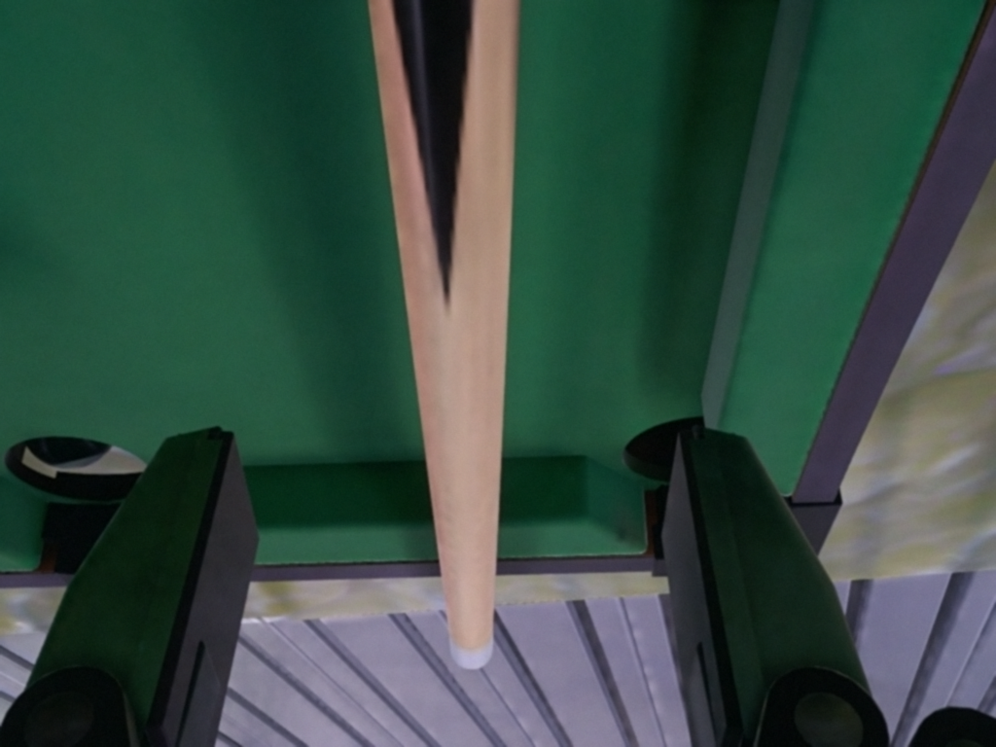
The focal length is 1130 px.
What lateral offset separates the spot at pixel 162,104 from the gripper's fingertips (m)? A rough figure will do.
0.05 to the left
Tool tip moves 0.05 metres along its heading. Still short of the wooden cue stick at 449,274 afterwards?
no
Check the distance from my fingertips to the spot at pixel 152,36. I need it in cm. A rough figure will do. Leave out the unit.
8
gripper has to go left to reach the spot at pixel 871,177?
no
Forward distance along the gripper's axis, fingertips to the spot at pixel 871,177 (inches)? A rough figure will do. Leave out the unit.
2
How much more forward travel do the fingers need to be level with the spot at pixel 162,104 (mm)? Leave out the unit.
61
